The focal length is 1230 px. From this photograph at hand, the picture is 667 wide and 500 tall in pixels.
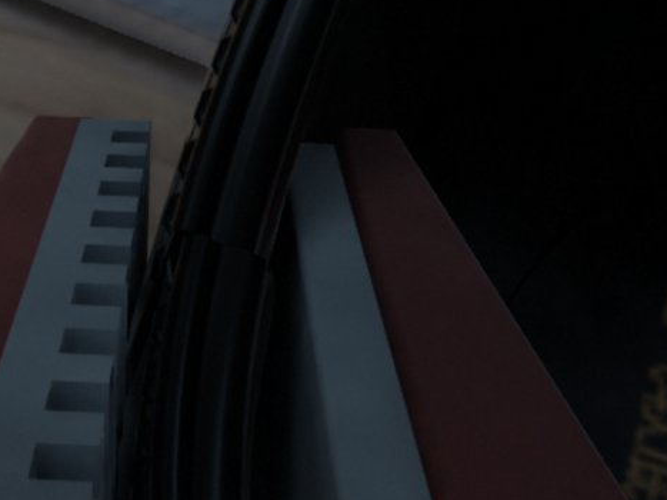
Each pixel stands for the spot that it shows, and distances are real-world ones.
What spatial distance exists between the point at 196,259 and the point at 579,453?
17 mm

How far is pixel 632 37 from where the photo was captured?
11.0 centimetres

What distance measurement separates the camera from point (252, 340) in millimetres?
51

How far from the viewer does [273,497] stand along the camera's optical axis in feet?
0.214

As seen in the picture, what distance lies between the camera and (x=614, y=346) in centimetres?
9.9

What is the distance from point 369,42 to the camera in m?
0.089

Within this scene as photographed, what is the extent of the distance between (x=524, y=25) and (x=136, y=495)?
72 millimetres

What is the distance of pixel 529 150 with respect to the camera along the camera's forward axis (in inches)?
4.13

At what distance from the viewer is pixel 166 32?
0.527 ft

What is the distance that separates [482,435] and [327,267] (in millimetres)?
15

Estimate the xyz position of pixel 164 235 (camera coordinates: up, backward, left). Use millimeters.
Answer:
(1, -53, 7)

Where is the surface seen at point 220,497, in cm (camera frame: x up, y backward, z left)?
(-0.9, -4.6, 0.4)

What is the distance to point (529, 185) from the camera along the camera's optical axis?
0.104 m

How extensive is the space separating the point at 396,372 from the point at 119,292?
0.038ft

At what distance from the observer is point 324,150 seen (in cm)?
7.0

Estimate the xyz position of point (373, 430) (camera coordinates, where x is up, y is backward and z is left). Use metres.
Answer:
(-0.006, -0.043, -0.001)
